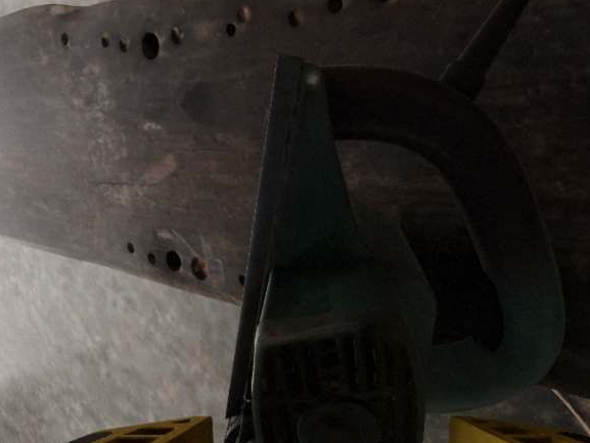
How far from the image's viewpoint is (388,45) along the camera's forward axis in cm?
24.4

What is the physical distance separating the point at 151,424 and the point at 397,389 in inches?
3.08

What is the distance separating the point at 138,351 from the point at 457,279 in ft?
5.683

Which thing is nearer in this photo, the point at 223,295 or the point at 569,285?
the point at 569,285

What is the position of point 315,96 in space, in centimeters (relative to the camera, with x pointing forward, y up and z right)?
(13.9, 4.3, 0.7)

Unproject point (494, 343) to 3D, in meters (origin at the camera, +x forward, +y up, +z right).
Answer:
(0.208, -0.066, 0.109)

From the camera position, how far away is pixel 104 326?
183.1 cm

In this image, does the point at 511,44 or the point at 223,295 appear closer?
the point at 511,44

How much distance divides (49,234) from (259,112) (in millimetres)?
370

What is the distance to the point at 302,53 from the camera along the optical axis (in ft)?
0.911

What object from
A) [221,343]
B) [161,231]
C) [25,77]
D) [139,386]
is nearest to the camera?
[161,231]

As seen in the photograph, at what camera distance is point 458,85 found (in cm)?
16.2

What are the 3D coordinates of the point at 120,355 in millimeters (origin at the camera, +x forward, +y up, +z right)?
(1815, -607, -786)

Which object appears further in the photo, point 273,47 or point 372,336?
point 273,47

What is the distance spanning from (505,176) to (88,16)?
0.409 m

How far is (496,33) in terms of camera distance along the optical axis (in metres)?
0.160

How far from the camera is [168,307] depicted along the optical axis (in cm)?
150.9

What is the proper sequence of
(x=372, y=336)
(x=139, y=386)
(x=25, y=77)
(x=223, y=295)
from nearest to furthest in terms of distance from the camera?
1. (x=372, y=336)
2. (x=223, y=295)
3. (x=25, y=77)
4. (x=139, y=386)

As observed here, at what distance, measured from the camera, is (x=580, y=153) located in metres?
0.200

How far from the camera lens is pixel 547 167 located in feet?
0.686

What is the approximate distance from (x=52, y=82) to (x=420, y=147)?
43.4cm

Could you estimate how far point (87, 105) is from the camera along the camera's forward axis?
420 mm
